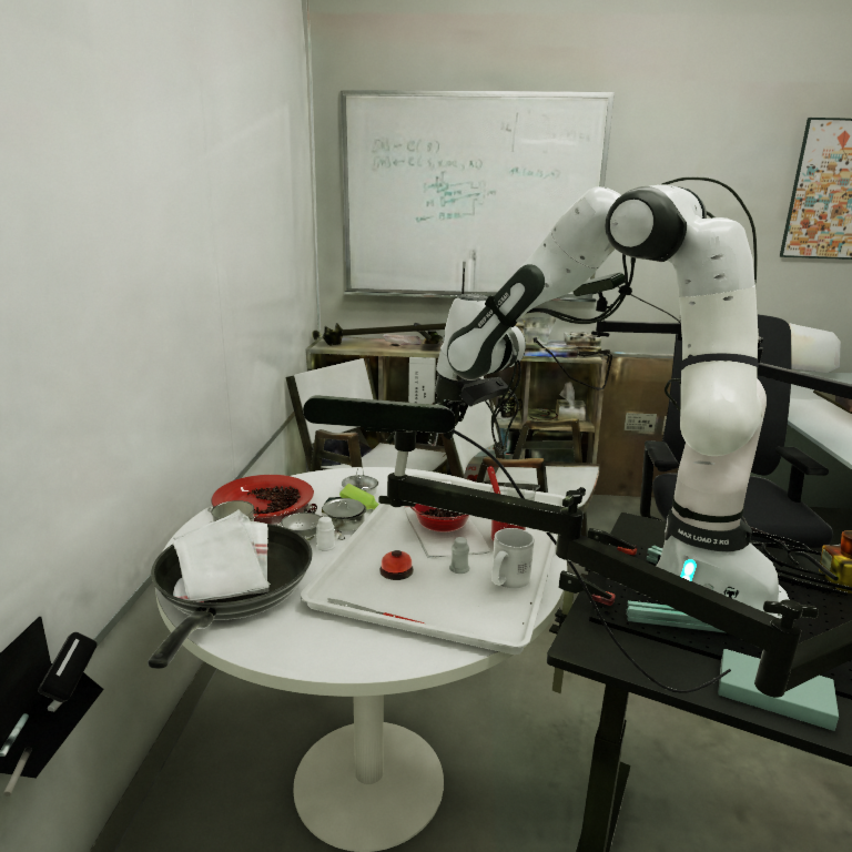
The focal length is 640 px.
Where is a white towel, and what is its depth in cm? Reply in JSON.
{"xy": [234, 546], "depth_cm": 129.4}
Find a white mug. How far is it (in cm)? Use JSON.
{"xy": [509, 553], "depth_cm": 128.6}
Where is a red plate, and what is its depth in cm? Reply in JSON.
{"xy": [243, 486], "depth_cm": 172.5}
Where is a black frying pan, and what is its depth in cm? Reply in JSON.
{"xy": [287, 576], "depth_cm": 133.8}
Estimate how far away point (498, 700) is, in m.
2.011
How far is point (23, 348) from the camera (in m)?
1.121
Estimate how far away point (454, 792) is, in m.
1.694
